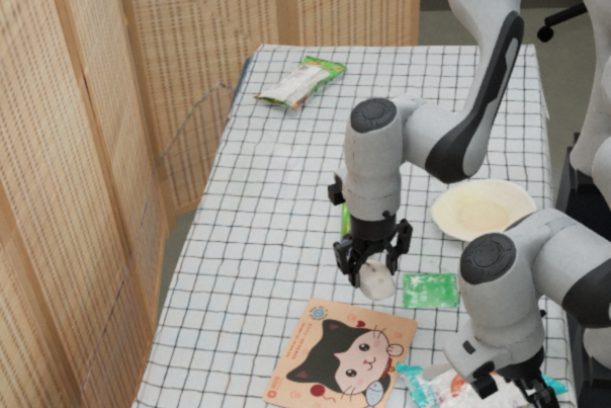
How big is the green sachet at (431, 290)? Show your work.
Physical size ~ 10.1 cm
Edge pixels: (402, 290), (458, 290)
Size in the image = 458 - 402 = 56 px
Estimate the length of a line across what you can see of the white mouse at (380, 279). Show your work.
Physical size ~ 5.7 cm
Edge pixels: (360, 279), (393, 279)
Size in the image = 393 - 360 = 33 px
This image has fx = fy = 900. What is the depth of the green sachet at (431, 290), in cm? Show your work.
Distance from the camera = focal length * physical size / size in the image = 900 * 10.1 / 56 = 162.3 cm
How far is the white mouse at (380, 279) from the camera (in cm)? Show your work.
Distance from the camera = focal length * physical size / size in the image = 900 * 5.7 / 33 = 155.5 cm
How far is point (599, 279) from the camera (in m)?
1.044
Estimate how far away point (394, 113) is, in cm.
132.8
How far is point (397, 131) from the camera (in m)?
1.336
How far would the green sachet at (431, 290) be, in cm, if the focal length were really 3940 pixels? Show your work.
Distance from the camera = focal length * physical size / size in the image = 3940 * 10.1 / 56 = 710.6 cm
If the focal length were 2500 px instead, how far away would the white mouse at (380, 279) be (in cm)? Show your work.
Distance from the camera = focal length * physical size / size in the image = 2500 * 5.7 / 33 = 431.8 cm
